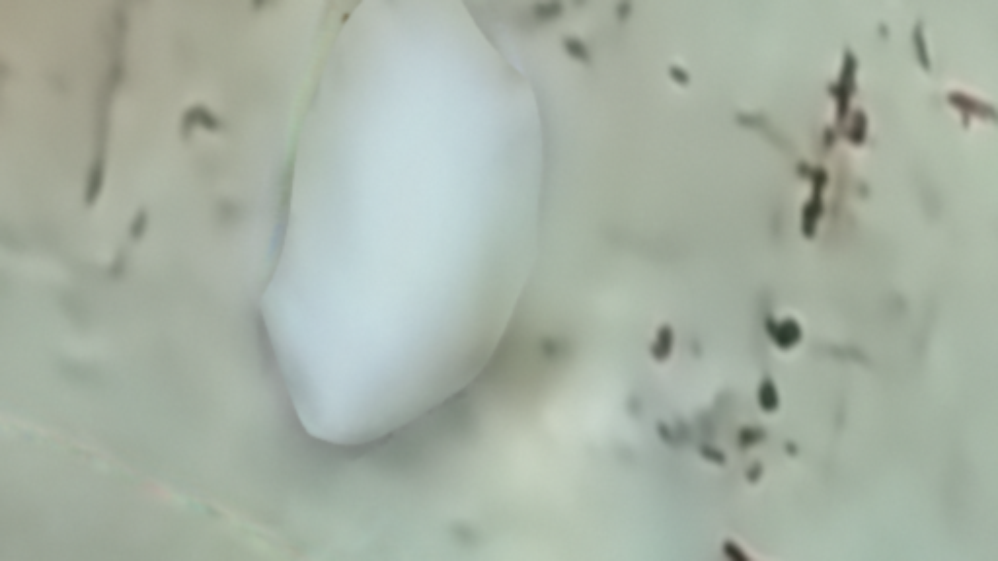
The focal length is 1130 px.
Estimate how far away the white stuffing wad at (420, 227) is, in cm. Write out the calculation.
True size: about 12.2 cm
Opposite edges: (292, 196), (535, 255)
Size in the image = sqrt((535 - 292)^2 + (255 - 196)^2) = 250 px
Distance from the camera = focal length * true size / size in the image = 1130 * 12.2 / 250 = 55.1 cm
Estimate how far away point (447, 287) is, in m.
0.525
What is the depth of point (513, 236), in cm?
56.2
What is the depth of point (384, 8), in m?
0.584
